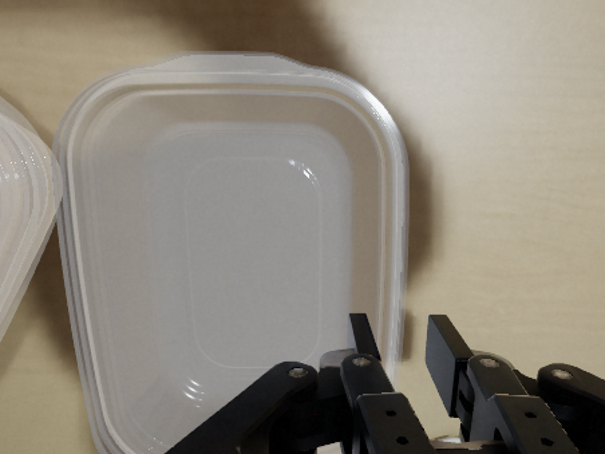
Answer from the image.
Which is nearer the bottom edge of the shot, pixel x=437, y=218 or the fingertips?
the fingertips

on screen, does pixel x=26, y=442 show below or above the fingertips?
below

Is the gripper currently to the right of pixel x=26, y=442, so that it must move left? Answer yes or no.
yes

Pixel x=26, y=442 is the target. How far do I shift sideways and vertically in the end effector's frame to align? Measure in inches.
left: 8.8, then down: 4.6

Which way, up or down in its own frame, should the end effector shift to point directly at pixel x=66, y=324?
down

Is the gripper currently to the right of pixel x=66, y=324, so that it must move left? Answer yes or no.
yes

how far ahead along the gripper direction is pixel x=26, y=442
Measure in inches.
3.6

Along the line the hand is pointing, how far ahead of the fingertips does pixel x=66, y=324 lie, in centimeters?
9.1

